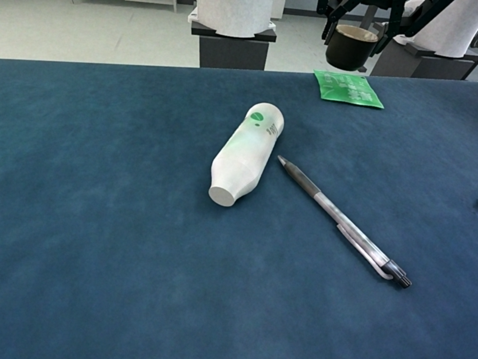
the white bottle at (265, 129) real width (millimetres) ... 37
the small black cup at (347, 38) real width (millimetres) ... 56
camera-nearest of the small black cup at (347, 38) and the silver pen ... silver pen
